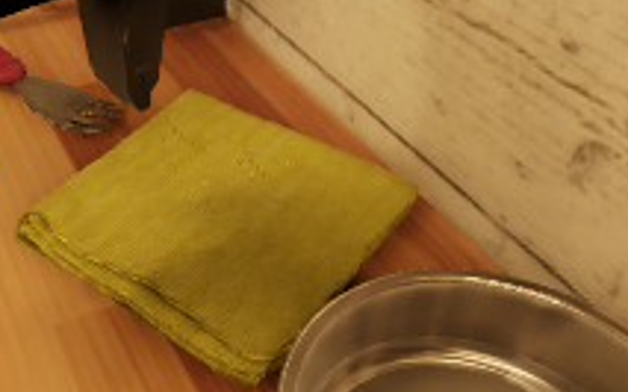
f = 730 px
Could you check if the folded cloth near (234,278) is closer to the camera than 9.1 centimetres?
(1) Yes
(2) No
(2) No
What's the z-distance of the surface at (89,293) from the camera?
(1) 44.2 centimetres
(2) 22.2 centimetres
(2) 22.2 centimetres
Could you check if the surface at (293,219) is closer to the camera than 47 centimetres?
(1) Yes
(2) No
(1) Yes
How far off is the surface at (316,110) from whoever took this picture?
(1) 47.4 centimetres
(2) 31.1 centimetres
(2) 31.1 centimetres
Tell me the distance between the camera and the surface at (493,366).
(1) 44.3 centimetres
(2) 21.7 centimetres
(2) 21.7 centimetres
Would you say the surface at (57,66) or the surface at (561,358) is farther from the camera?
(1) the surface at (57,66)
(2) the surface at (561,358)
(1) the surface at (57,66)
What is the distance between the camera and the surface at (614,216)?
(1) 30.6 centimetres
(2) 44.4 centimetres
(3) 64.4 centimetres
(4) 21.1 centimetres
(4) 21.1 centimetres
